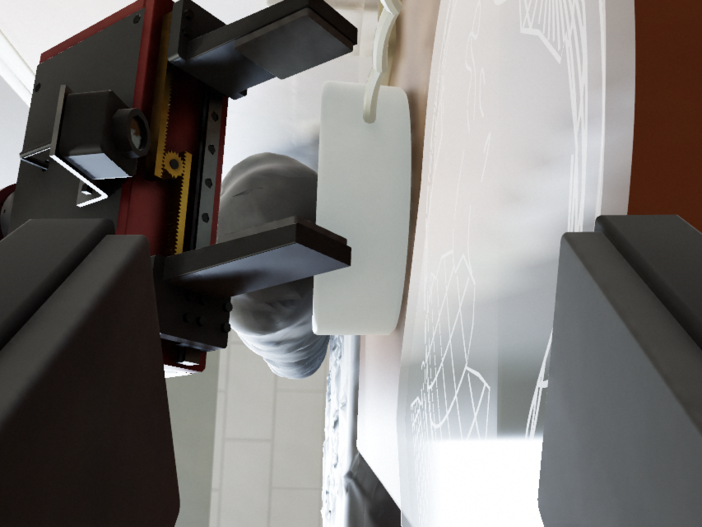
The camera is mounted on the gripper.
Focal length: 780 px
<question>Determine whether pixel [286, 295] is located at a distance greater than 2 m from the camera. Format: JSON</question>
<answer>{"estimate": false}</answer>
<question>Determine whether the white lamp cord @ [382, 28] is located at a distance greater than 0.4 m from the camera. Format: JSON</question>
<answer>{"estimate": false}</answer>
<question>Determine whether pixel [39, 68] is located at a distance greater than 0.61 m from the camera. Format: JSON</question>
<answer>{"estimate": false}</answer>
